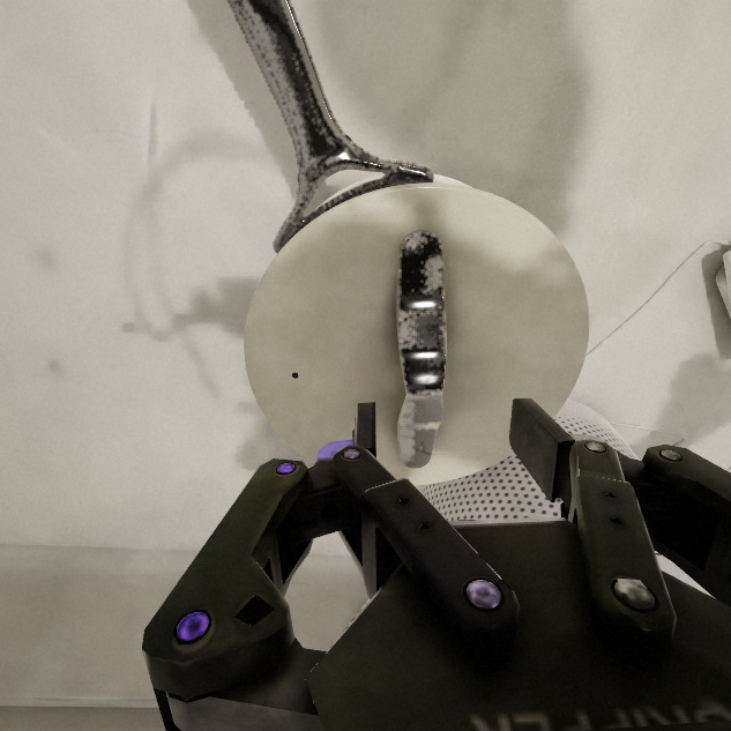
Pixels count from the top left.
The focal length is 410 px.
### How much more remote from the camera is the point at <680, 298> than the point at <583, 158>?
5.7 centimetres

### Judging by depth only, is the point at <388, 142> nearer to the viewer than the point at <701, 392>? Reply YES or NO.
YES

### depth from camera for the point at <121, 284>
33.3 centimetres

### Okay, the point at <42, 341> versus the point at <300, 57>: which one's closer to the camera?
The point at <300, 57>

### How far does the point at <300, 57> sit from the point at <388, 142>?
12.0 centimetres

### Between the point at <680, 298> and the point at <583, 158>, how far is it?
15.6 centimetres

